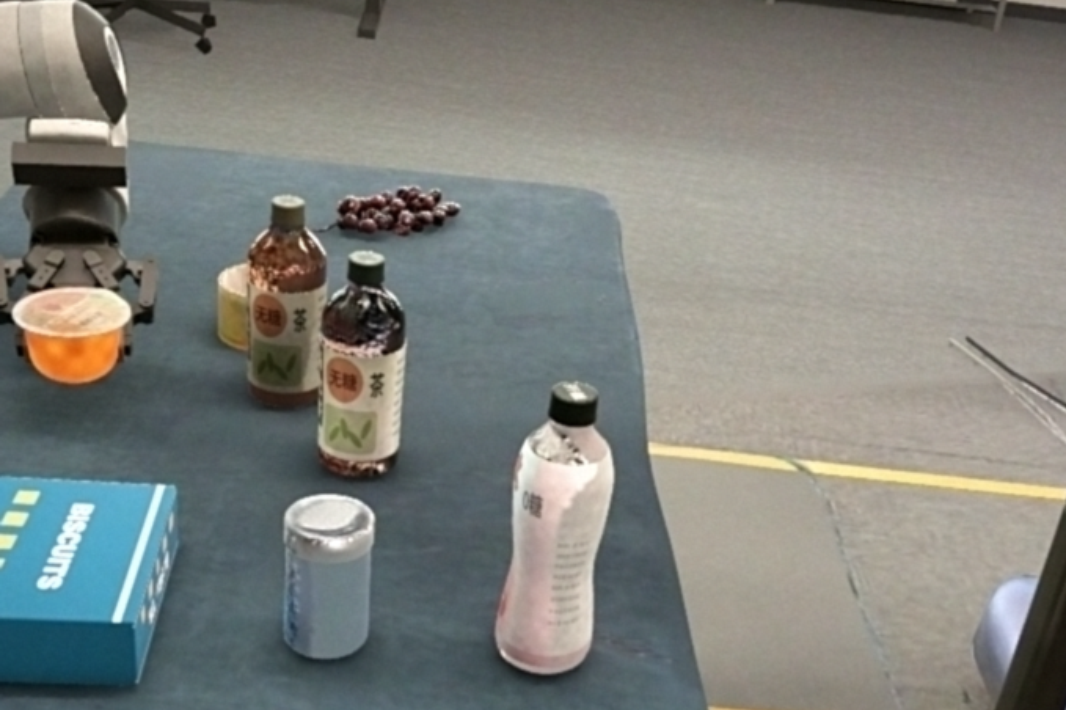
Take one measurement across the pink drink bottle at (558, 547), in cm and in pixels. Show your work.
Real span ≈ 5.5 cm
Opposite edges: (513, 542), (596, 552)
Apparent span = √((596 - 513)² + (552 - 542)²) = 84 px
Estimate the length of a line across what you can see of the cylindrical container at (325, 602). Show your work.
Real span ≈ 5.5 cm
Opposite edges: (284, 601), (368, 604)
Apparent span = √((368 - 284)² + (604 - 601)²) = 84 px
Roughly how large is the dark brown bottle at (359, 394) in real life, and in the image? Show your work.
Real span ≈ 15.8 cm
Opposite edges: (355, 475), (366, 286)
Apparent span = √((366 - 355)² + (475 - 286)²) = 189 px
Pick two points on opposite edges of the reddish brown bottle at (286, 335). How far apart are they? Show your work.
Real span ≈ 15.9 cm
Opposite edges: (286, 226), (286, 406)
Apparent span = 406 - 226 = 180 px
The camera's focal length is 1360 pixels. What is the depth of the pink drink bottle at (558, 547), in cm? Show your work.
Depth = focal length · real span / apparent span = 1360 · 5.5 / 84 = 89.0 cm
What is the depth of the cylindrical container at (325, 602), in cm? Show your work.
Depth = focal length · real span / apparent span = 1360 · 5.5 / 84 = 89.0 cm
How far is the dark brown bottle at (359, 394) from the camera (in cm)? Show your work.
Depth = focal length · real span / apparent span = 1360 · 15.8 / 189 = 113.7 cm
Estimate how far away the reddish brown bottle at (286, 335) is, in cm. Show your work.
Depth = focal length · real span / apparent span = 1360 · 15.9 / 180 = 120.1 cm
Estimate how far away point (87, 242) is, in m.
1.180
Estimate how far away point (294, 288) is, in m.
1.141
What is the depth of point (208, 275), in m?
1.424
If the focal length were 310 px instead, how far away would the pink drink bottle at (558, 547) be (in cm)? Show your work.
Depth = focal length · real span / apparent span = 310 · 5.5 / 84 = 20.3 cm
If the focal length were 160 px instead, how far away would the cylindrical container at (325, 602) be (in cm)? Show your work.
Depth = focal length · real span / apparent span = 160 · 5.5 / 84 = 10.5 cm
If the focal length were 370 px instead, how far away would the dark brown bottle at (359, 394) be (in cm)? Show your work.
Depth = focal length · real span / apparent span = 370 · 15.8 / 189 = 30.9 cm
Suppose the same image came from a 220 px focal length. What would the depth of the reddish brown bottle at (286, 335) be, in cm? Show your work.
Depth = focal length · real span / apparent span = 220 · 15.9 / 180 = 19.4 cm
